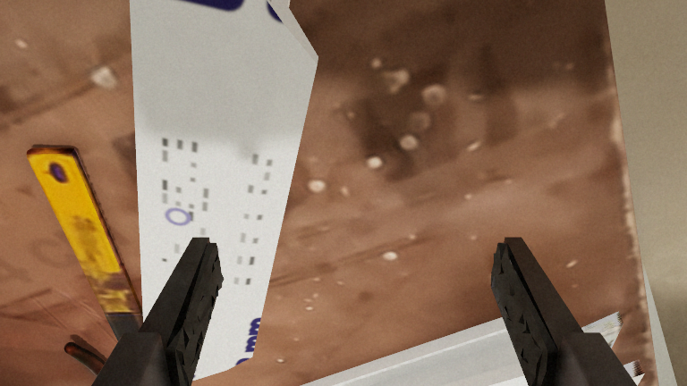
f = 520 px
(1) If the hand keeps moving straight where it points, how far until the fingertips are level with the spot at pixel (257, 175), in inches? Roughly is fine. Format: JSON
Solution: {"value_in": 2}
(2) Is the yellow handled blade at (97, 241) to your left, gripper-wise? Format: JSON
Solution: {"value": true}
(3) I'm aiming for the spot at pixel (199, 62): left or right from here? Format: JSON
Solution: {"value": "left"}
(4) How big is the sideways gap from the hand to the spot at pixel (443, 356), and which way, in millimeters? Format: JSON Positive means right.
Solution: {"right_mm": 57}
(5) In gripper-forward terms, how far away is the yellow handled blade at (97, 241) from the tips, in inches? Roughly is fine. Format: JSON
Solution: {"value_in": 4}
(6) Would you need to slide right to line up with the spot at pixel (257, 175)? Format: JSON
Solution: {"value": false}
